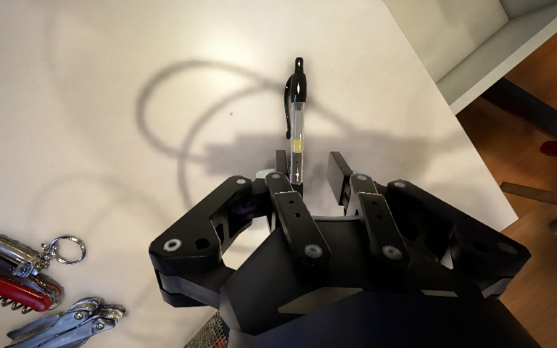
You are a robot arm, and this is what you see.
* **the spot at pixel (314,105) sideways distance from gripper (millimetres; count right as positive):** +7
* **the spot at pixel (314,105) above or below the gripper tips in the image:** above
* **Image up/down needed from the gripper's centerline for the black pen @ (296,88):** up
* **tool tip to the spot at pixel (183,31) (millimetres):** 122
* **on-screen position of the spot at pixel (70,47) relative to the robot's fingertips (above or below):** above
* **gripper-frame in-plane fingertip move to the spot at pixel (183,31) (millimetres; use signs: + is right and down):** (-82, -84)
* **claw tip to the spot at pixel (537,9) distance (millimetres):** 339
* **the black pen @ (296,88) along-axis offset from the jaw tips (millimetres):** 12
